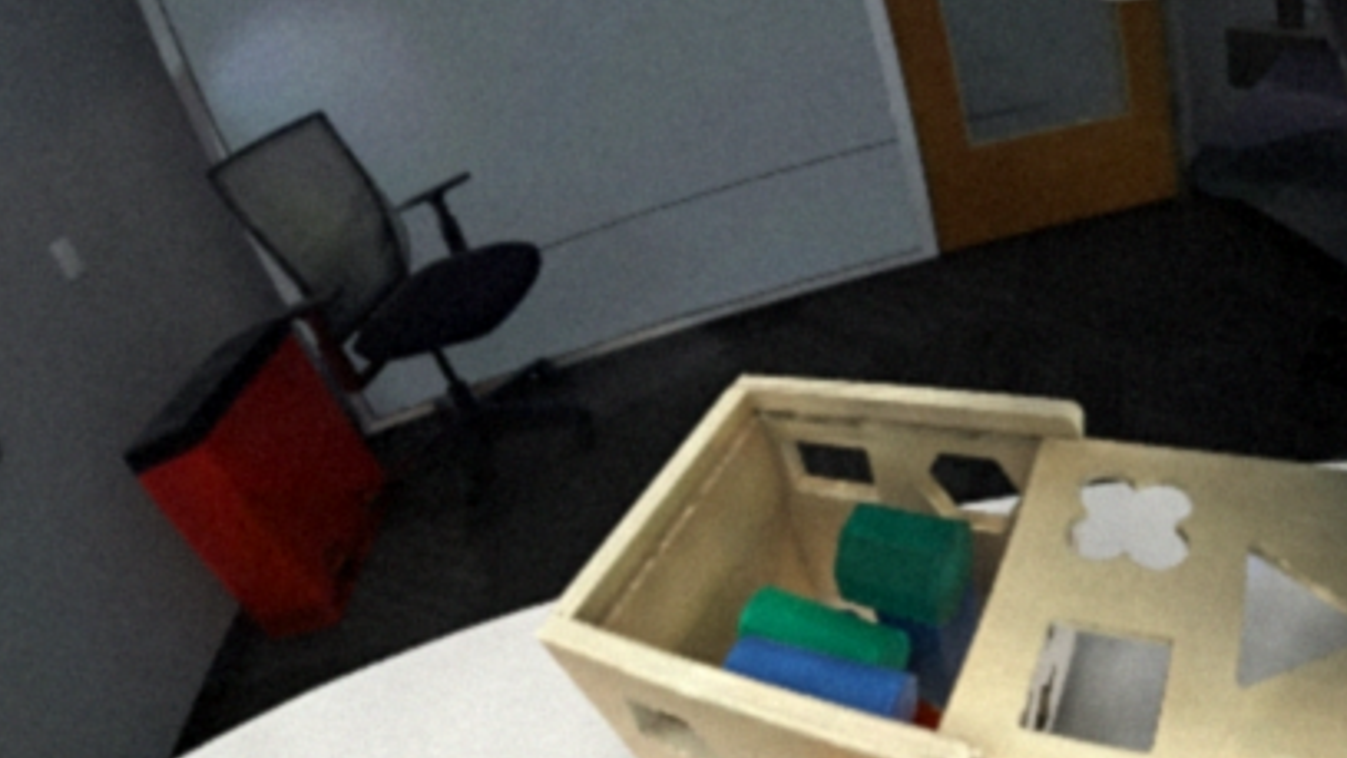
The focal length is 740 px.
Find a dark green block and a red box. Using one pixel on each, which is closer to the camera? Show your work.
Dark green block: pixel (885, 544), depth ~ 25.0 cm
Red box: pixel (302, 484), depth ~ 163.2 cm
Depths: 25.0 < 163.2
Closer to the camera: dark green block
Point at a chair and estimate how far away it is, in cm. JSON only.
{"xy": [398, 326], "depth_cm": 159.3}
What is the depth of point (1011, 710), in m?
0.166
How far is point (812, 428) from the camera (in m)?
0.292
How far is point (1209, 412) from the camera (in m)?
1.309
